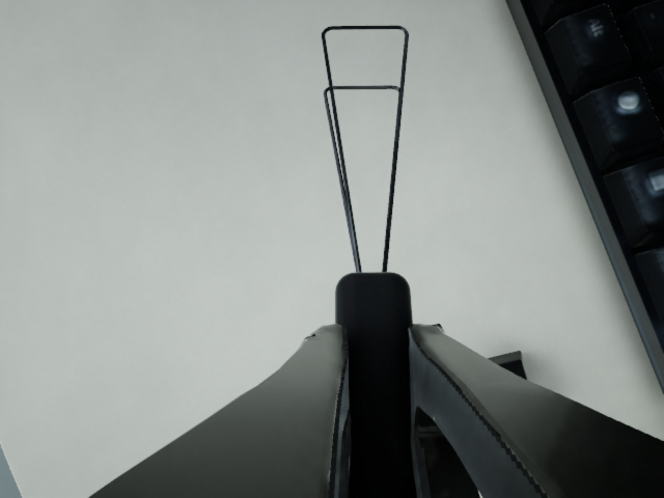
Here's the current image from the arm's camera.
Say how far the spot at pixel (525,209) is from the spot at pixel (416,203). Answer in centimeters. approx 3.5 centimeters
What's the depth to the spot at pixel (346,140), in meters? It's 0.216 meters away.
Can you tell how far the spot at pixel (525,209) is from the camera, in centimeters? Around 20.1 centimeters.
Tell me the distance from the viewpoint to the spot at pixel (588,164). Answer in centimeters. It's about 18.5 centimeters away.
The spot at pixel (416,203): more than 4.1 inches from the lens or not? Yes
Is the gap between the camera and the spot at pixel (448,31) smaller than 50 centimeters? Yes
